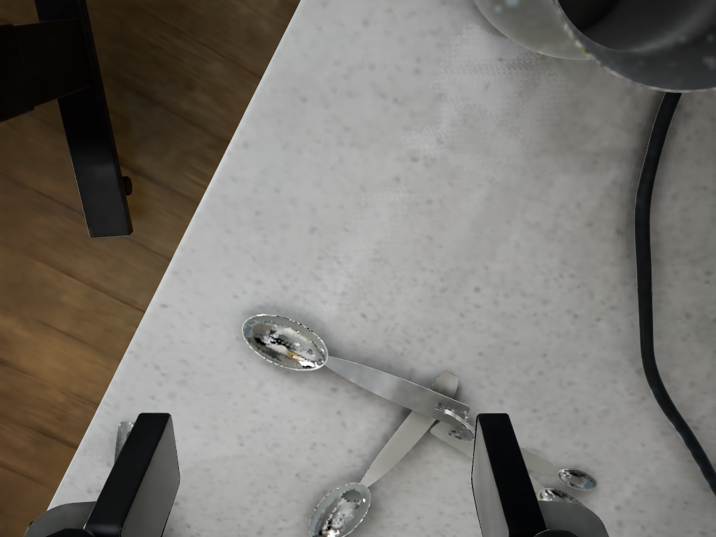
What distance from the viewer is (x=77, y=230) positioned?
1.337 m

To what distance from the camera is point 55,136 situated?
1265mm

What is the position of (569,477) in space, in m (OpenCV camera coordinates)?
(0.129, 0.128, 0.412)

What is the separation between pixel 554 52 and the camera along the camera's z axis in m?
0.247

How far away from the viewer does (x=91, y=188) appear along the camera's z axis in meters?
1.237

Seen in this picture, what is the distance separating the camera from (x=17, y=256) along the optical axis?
136.1 cm

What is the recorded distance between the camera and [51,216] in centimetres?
132.7

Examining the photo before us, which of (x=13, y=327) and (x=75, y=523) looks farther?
(x=13, y=327)

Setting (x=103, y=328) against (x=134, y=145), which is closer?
(x=134, y=145)

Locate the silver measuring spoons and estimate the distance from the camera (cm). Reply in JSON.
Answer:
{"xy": [342, 514], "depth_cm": 42.9}

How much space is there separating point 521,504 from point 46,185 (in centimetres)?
135.0

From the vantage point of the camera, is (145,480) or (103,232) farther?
(103,232)

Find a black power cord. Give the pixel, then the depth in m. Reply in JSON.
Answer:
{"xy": [648, 348], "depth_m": 0.341}

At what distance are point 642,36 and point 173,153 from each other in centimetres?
112.0

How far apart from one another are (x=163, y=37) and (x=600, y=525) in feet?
4.013

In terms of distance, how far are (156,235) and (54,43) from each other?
42.1cm

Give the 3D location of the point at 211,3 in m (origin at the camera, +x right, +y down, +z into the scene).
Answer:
(-0.254, -0.460, 1.168)

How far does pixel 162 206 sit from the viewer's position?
51.74 inches

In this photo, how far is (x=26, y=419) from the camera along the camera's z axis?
1516mm
